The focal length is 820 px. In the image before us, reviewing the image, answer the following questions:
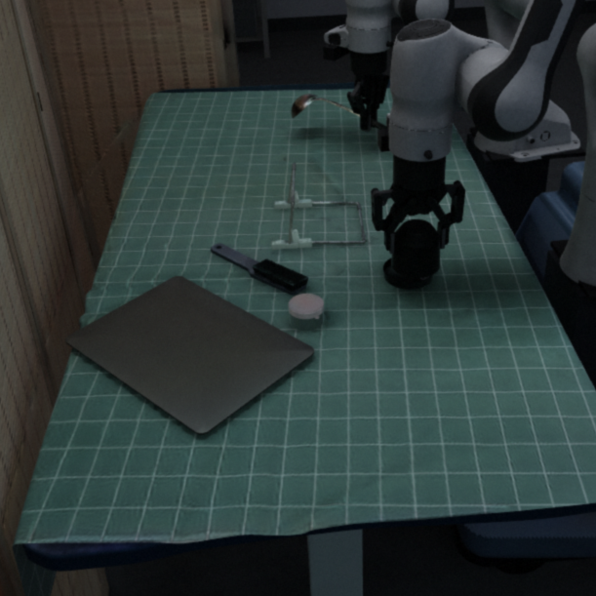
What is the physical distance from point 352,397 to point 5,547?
0.447 m

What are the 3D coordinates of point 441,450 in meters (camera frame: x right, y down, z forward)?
(0.176, 0.186, 1.003)

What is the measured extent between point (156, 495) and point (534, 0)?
29.00 inches

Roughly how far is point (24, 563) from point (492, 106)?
77.0 centimetres

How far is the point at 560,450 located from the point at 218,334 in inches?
19.62

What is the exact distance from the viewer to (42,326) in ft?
4.720

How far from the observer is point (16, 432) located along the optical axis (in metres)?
1.138

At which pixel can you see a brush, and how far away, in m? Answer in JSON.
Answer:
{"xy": [256, 270], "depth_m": 1.326}

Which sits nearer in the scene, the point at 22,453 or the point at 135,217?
the point at 22,453

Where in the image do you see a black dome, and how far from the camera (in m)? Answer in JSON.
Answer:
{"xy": [422, 239], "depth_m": 1.197}

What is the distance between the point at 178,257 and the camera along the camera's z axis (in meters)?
1.402

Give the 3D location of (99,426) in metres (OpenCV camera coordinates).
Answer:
(-0.251, 0.162, 1.073)

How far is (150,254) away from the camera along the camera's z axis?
1.414 meters

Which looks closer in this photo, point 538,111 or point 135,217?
point 538,111

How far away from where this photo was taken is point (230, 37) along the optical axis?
203.2 centimetres

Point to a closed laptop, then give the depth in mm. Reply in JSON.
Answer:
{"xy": [149, 354], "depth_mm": 1167}

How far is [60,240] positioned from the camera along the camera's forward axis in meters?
1.725

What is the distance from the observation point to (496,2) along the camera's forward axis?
1546 mm

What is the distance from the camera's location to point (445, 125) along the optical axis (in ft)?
3.565

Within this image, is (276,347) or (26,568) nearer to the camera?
(26,568)
